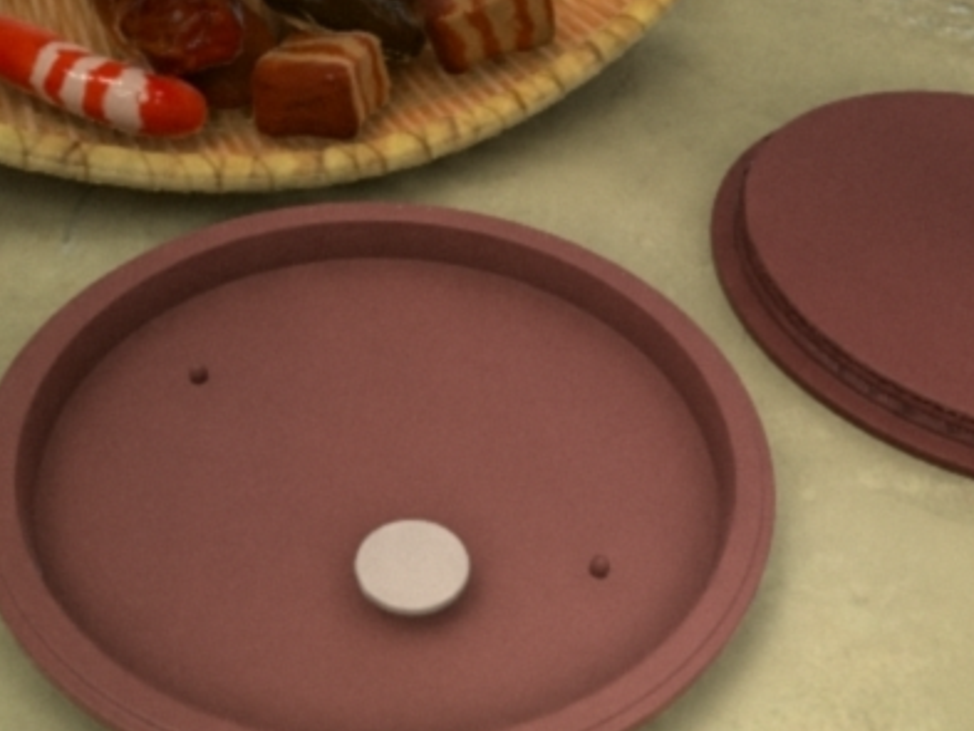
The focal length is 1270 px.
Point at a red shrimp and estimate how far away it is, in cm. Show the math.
Location: (35, 68)
Opposite edges: (49, 102), (71, 42)
Size in the image = sqrt((71 - 49)^2 + (102 - 42)^2) = 64 px
True size: about 1.4 cm
Distance from the camera = focal length * true size / size in the image = 1270 * 1.4 / 64 = 27.8 cm
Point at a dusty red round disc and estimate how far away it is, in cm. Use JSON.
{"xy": [385, 590], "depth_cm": 21.4}
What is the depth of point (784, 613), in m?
0.23
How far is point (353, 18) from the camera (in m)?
0.31
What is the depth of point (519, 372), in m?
0.26
